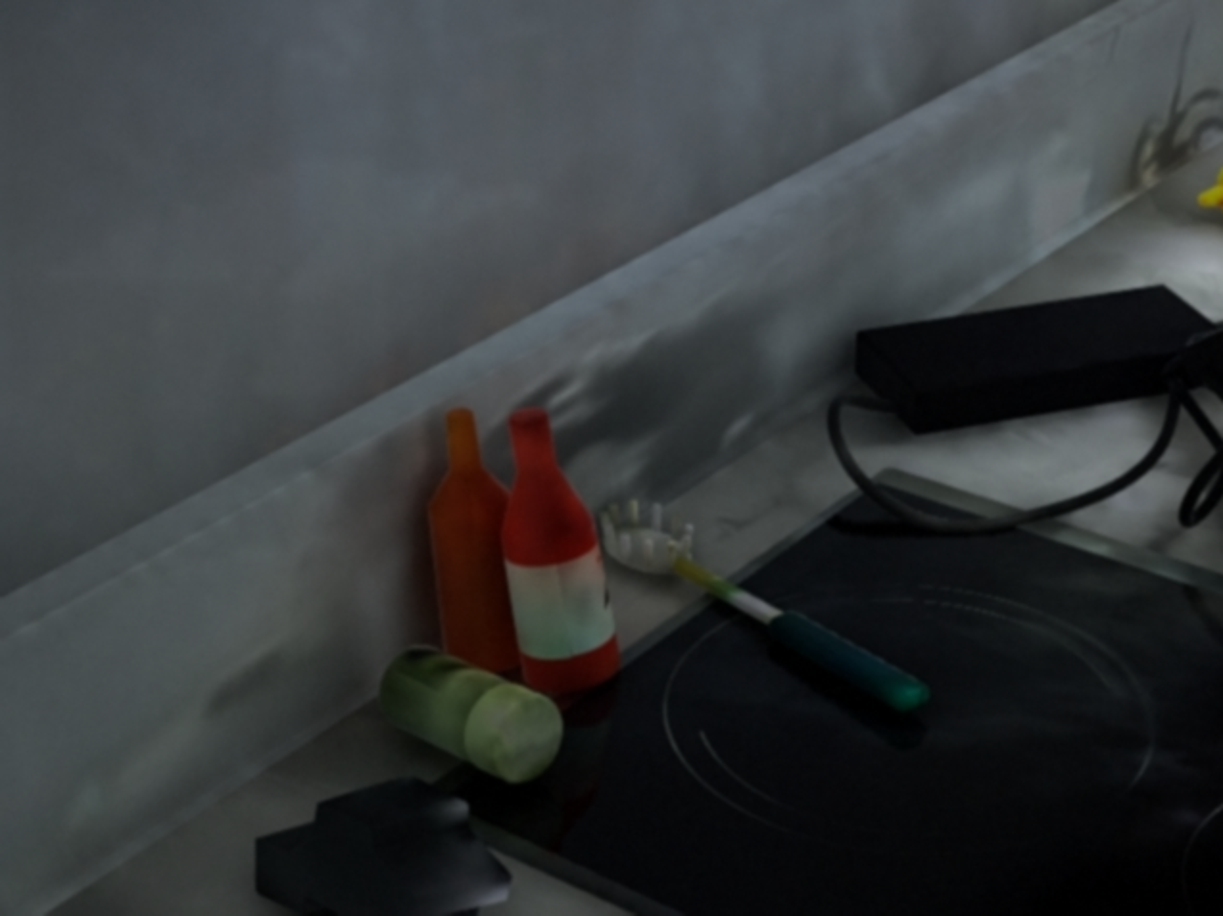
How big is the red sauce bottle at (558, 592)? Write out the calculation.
True span ≈ 10.7 cm
Endpoints: (528, 409), (575, 691)
Apparent span = √((575 − 528)² + (691 − 409)²) = 286 px
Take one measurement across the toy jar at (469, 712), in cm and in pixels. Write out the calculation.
True span ≈ 3.0 cm
Endpoints: (450, 752), (489, 674)
Apparent span = √((489 − 450)² + (752 − 674)²) = 87 px
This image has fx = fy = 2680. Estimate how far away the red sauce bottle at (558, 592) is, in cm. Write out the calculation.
Depth = focal length × true span / apparent span = 2680 × 10.7 / 286 = 100.3 cm
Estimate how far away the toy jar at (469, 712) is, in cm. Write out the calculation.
Depth = focal length × true span / apparent span = 2680 × 3.0 / 87 = 92.4 cm
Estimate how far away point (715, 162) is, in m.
1.135
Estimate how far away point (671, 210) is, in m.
1.116
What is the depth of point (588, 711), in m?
0.974
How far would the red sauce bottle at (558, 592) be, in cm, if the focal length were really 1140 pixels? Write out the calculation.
Depth = focal length × true span / apparent span = 1140 × 10.7 / 286 = 42.7 cm
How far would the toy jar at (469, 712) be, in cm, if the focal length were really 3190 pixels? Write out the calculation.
Depth = focal length × true span / apparent span = 3190 × 3.0 / 87 = 110.0 cm
